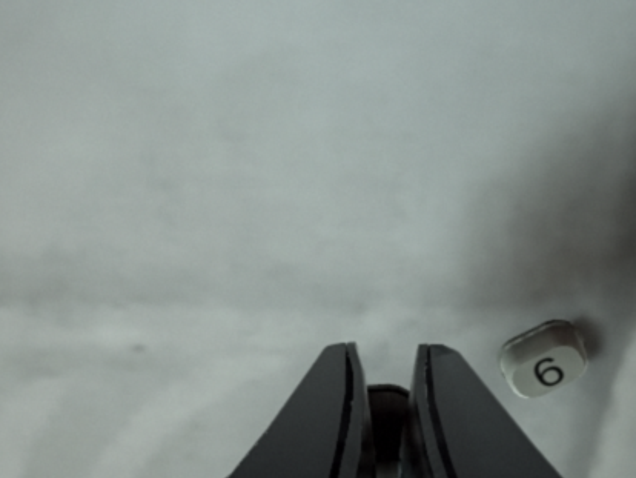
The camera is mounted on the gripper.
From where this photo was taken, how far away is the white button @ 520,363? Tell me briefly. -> Roughly 123 mm from the viewpoint.
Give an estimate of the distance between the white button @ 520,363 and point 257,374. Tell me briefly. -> They're about 34 mm apart.
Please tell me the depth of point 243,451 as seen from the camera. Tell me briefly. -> The depth is 135 mm.
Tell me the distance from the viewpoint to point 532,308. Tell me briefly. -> I'd estimate 123 mm.
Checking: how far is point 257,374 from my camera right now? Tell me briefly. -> Estimated at 128 mm.
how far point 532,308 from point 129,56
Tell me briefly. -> Roughly 58 mm.
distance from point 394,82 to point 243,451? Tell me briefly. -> It comes to 56 mm.
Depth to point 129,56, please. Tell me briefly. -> I'd say 107 mm.
